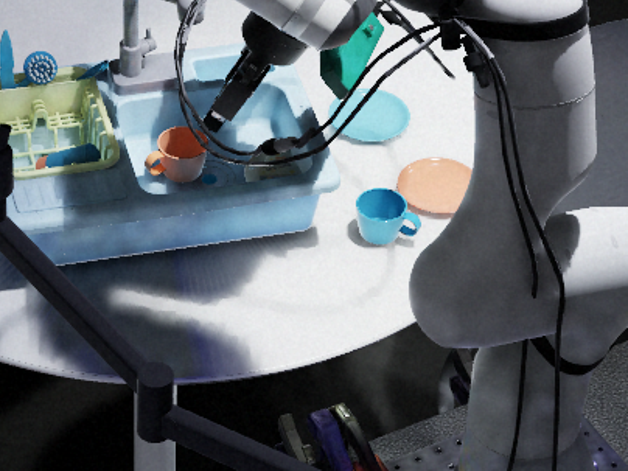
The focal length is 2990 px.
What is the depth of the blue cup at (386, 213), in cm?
354.4
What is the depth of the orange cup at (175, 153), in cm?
345.0
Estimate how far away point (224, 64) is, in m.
3.52
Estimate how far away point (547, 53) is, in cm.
267.3
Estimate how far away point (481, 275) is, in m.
2.74
